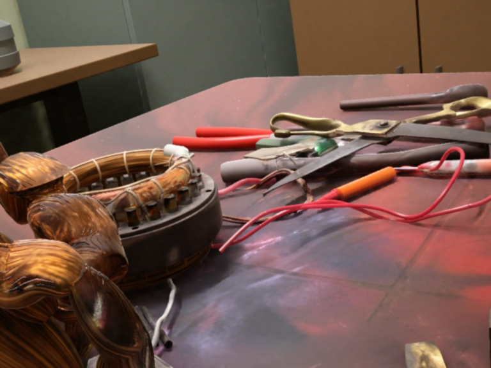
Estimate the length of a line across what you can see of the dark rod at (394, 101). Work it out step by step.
True span: about 14.8 cm
Edge pixels: (341, 109), (487, 89)
Apparent span = sqrt((487 - 341)^2 + (109 - 89)^2) = 147 px
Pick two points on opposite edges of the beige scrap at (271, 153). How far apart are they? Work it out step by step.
True span: about 5.9 cm
Edge pixels: (243, 157), (314, 148)
Apparent span = sqrt((314 - 243)^2 + (157 - 148)^2) = 72 px
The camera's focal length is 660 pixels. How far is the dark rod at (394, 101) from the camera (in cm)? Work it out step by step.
Distance from the camera = focal length * true span / apparent span = 660 * 14.8 / 147 = 66.4 cm
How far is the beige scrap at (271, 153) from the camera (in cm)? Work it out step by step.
Distance from the camera = focal length * true span / apparent span = 660 * 5.9 / 72 = 54.1 cm
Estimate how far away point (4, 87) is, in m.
1.174
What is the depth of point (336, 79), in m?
0.852
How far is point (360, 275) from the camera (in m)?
0.369
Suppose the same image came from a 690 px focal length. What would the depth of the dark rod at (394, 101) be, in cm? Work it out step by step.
Distance from the camera = focal length * true span / apparent span = 690 * 14.8 / 147 = 69.5 cm
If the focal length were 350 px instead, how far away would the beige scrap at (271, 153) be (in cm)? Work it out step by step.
Distance from the camera = focal length * true span / apparent span = 350 * 5.9 / 72 = 28.7 cm
